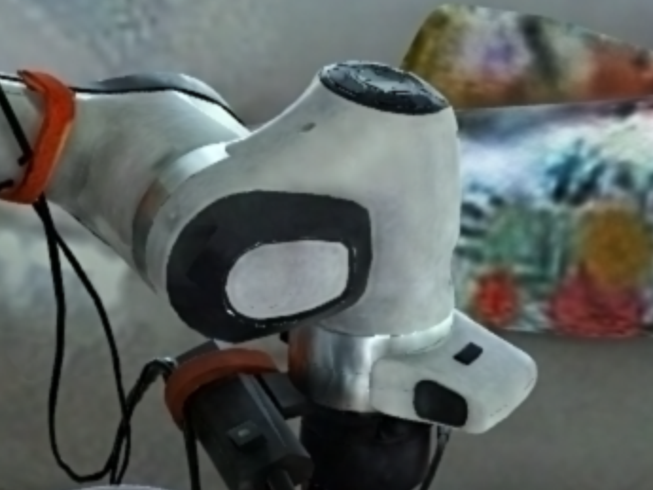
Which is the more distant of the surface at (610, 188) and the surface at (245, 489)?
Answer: That would be the surface at (610, 188).
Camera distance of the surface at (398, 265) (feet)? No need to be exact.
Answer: Approximately 8 feet.
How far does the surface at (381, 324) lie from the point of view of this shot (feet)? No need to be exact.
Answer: Estimated at 8 feet.
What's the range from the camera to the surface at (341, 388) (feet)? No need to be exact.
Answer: The depth is 8 feet.
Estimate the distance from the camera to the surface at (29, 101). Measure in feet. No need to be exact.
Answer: 8 feet, roughly.
